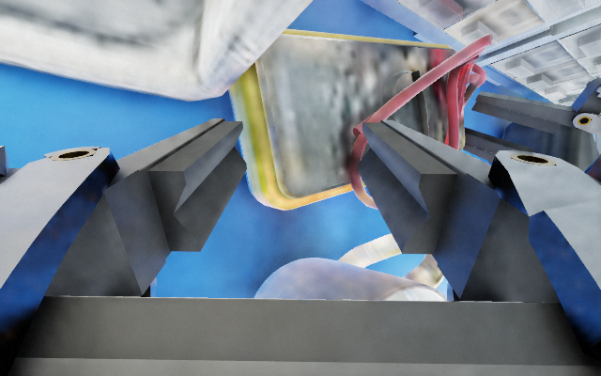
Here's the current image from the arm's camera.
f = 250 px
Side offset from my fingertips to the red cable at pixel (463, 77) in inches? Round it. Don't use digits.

Right: four inches

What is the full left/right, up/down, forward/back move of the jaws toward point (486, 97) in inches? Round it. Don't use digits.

Right: six inches / up: zero inches / forward: four inches

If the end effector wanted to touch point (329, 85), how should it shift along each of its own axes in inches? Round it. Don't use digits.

Right: one inch / up: one inch / forward: one inch

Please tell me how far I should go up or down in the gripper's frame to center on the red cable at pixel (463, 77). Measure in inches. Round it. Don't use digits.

Up: one inch

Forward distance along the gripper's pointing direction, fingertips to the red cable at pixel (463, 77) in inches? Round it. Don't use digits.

Three inches

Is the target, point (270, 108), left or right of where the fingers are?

Left

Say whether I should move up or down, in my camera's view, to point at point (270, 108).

Up

